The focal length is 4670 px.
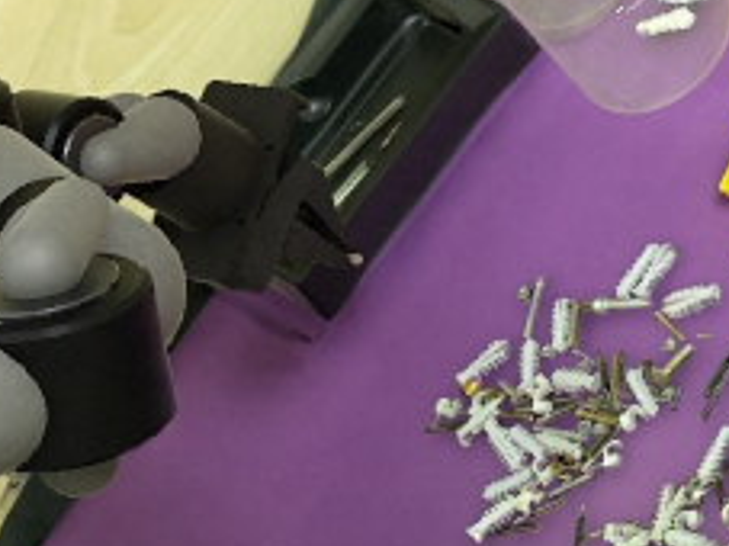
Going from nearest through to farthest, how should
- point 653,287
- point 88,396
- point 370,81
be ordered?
point 88,396
point 653,287
point 370,81

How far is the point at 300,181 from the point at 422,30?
25.6 cm

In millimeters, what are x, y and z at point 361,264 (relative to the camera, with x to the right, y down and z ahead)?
(-2, -4, 2439)

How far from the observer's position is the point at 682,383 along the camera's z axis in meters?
2.268

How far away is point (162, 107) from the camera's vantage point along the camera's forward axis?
2.231m

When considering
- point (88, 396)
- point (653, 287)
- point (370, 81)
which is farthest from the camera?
point (370, 81)

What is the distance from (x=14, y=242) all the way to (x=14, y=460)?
0.289 ft

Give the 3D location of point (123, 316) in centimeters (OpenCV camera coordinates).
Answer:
(-9.7, 1.7, 187.8)

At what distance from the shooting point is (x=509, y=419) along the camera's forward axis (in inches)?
91.47

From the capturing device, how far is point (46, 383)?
1.872 meters

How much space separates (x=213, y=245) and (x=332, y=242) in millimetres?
91

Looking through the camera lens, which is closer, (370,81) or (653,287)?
(653,287)

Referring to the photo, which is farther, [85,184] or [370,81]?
[370,81]

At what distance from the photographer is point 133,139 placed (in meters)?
2.200

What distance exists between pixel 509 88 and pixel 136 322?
0.604m

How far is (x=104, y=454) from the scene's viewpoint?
1887 mm

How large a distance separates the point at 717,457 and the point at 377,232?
0.960 ft

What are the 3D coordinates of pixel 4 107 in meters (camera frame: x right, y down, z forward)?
(-0.165, -0.076, 2.155)

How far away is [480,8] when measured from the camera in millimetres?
2454

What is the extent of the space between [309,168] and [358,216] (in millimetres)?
145

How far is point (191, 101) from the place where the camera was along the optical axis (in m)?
2.255

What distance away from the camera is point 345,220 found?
95.62 inches
